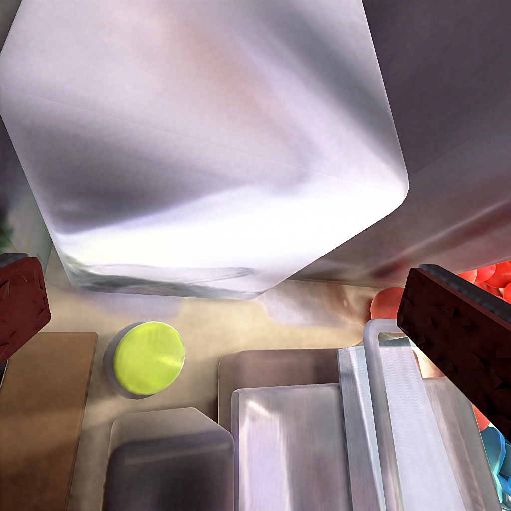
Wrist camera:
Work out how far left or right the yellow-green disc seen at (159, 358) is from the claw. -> Left by 5.7 cm
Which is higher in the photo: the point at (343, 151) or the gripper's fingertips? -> The point at (343, 151)
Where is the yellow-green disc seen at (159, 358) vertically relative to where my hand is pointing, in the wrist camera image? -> Down by 10.5 cm
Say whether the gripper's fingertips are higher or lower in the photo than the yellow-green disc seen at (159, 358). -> Higher
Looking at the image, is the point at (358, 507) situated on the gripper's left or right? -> Right
